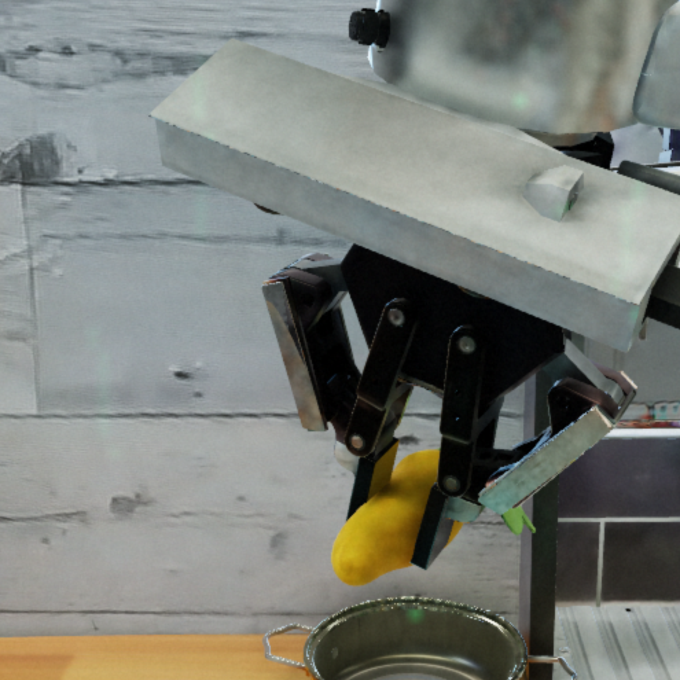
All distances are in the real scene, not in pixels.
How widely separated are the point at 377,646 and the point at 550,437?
204mm

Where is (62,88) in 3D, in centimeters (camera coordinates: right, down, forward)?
(-12.3, -11.2, 50.2)

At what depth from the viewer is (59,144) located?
0.508m

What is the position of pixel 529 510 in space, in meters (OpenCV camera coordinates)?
(0.087, 0.079, 0.497)

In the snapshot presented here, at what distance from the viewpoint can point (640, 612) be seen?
56.8cm

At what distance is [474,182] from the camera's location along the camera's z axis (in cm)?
26.2

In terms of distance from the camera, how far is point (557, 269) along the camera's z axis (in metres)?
0.243

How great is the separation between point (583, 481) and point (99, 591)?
10.00 inches

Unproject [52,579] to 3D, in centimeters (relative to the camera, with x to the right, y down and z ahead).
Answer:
(-14.5, 12.2, 55.6)

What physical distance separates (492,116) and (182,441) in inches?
11.31

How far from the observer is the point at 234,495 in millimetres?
541

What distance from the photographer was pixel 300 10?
1.596 feet

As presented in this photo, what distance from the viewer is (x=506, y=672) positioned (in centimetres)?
48.8

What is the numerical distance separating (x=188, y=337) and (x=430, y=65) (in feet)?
0.833

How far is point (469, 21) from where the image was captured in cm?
29.3

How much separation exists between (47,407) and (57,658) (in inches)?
4.90

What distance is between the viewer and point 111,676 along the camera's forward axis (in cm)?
52.1

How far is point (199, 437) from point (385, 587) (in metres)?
0.120
